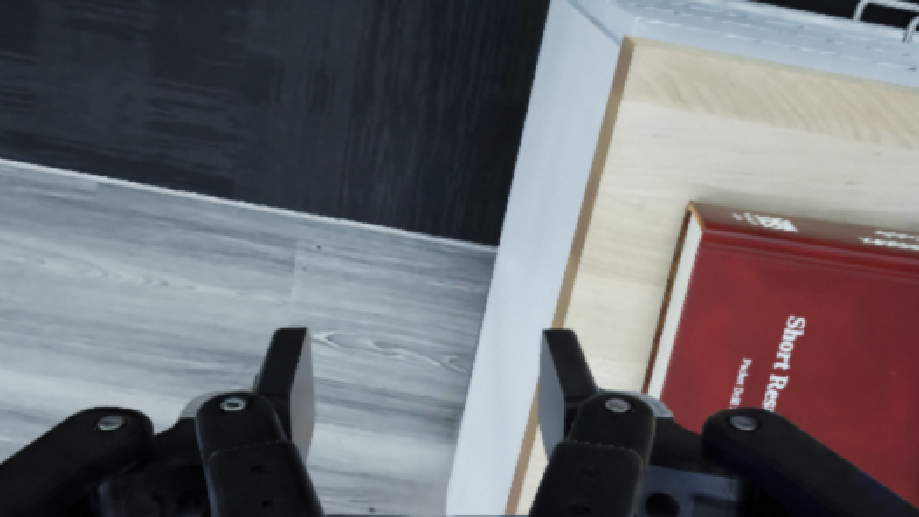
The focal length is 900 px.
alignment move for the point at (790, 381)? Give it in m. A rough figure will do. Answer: Right 0.17m, down 0.09m
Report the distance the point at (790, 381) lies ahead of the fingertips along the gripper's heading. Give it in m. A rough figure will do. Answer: 0.20m
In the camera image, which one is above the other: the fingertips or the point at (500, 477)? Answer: The fingertips
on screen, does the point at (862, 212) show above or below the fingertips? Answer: Above
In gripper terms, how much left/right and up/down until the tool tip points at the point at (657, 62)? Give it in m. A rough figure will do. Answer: Right 0.10m, up 0.05m
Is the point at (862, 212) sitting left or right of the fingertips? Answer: Right
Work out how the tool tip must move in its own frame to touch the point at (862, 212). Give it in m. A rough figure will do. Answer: Right 0.20m, down 0.02m, forward 0.23m
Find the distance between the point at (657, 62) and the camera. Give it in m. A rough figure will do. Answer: 0.40m
